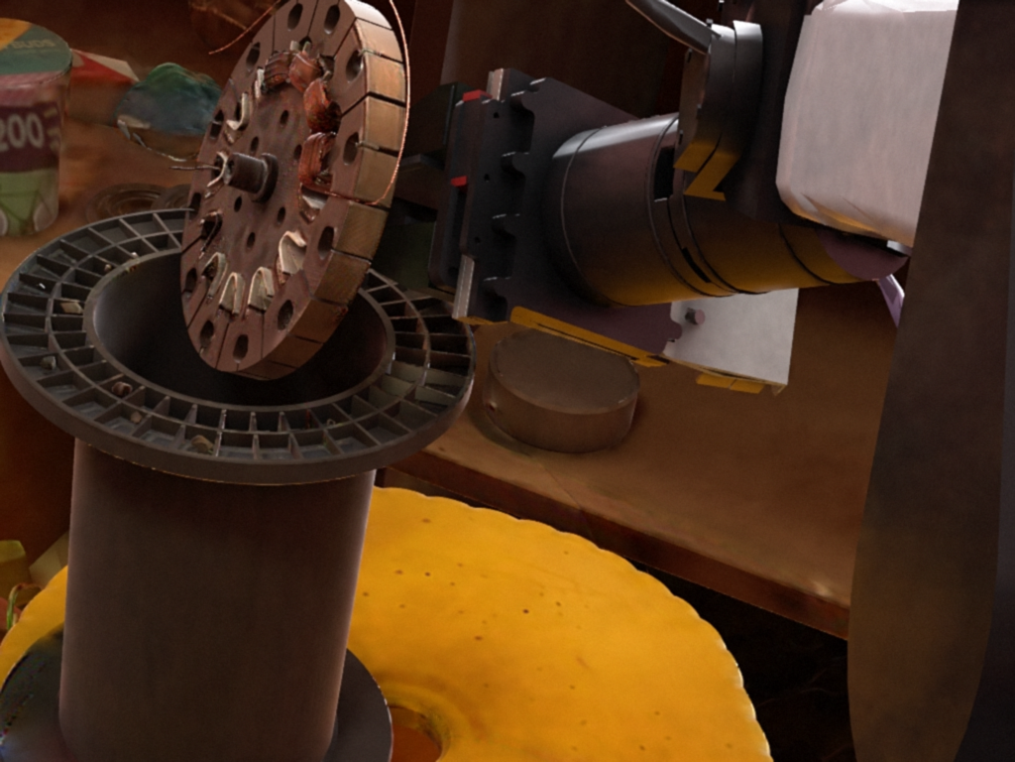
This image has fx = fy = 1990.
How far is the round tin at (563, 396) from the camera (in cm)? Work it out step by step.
True size ~ 8.1 cm
Opposite edges: (486, 373), (632, 417)
Size in the image = sqrt((632 - 486)**2 + (417 - 373)**2) = 152 px
Distance = focal length * true size / size in the image = 1990 * 8.1 / 152 = 106.0 cm
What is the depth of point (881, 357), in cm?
118.7
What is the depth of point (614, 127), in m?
0.615
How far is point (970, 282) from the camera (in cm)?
26.3
